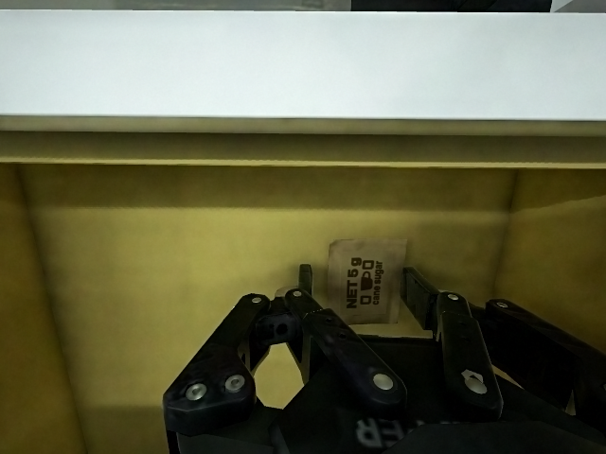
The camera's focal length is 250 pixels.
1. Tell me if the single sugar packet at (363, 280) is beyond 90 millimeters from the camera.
yes
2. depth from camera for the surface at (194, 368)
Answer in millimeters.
74
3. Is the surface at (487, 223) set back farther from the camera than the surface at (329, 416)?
yes
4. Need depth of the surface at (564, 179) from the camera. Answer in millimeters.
124
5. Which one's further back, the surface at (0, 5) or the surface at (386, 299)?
surface at (0, 5)
